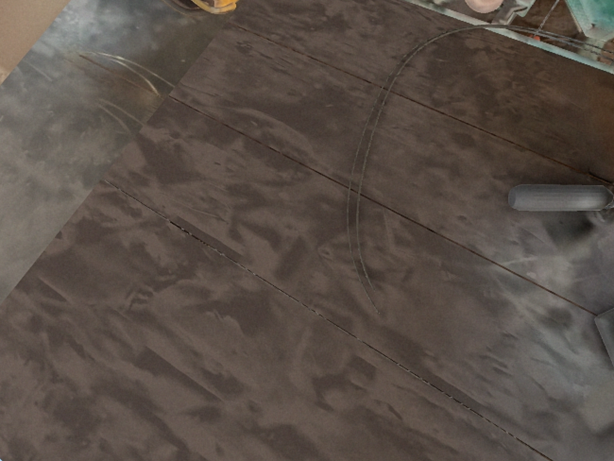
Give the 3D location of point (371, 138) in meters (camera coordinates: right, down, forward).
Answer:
(0.090, -0.125, 0.506)

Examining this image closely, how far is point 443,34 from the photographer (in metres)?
0.544

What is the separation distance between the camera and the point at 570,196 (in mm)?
414

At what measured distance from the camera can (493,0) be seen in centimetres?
141.7

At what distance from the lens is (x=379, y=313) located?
432mm

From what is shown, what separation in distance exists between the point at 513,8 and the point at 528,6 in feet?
0.203

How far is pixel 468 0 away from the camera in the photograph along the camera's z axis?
148.2 centimetres

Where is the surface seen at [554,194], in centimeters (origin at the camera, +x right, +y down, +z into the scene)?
(28.8, -4.2, 41.7)

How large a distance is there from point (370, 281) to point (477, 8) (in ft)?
5.034

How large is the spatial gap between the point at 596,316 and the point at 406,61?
0.408 m

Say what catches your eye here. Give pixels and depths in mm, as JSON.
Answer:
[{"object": "long screwdriver", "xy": [527, 196], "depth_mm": 420}]

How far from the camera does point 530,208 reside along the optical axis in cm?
42.7

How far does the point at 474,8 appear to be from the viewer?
149.1 cm

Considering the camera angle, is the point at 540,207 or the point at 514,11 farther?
the point at 514,11

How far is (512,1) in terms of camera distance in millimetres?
1534

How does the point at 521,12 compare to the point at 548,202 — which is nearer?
the point at 548,202

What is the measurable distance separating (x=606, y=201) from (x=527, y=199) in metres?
0.087
